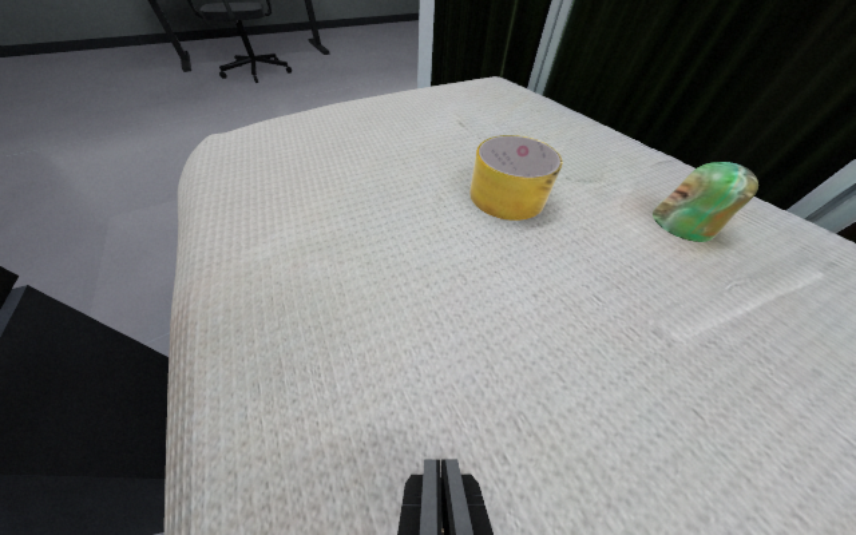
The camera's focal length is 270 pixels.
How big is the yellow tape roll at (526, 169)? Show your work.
Physical size ≈ 7.9 cm
Edge pixels: (473, 171), (553, 184)
Apparent size = sqrt((553 - 473)^2 + (184 - 171)^2) = 81 px
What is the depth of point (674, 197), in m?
0.274
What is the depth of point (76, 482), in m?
0.218
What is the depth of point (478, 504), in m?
0.093
